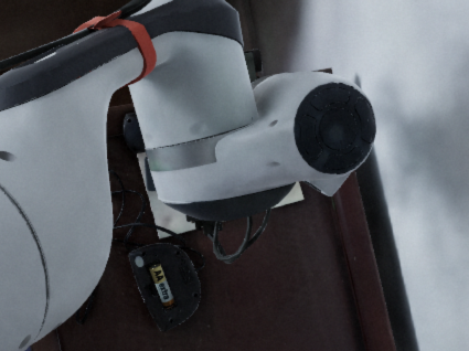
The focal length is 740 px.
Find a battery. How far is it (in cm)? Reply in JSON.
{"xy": [161, 290], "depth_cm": 86.4}
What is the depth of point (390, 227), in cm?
95.1
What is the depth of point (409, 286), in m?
0.923
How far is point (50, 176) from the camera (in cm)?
38.4
